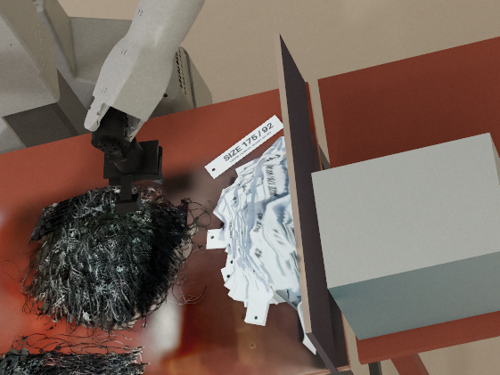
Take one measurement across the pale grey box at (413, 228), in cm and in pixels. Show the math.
Physical size ≈ 32.7 cm
Endpoints: (398, 153), (434, 324)
Size in pixels = √((434 - 398)² + (324 - 153)²) = 175 px
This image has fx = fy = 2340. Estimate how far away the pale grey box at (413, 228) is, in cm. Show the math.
Distance = focal length · physical size / size in pixels = 2340 · 32.7 / 175 = 437.2 cm
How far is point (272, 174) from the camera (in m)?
4.435
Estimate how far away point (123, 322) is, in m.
4.425
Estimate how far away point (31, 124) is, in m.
4.836
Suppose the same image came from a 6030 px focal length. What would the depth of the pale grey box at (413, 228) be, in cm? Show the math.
Distance = focal length · physical size / size in pixels = 6030 · 32.7 / 175 = 1126.7 cm
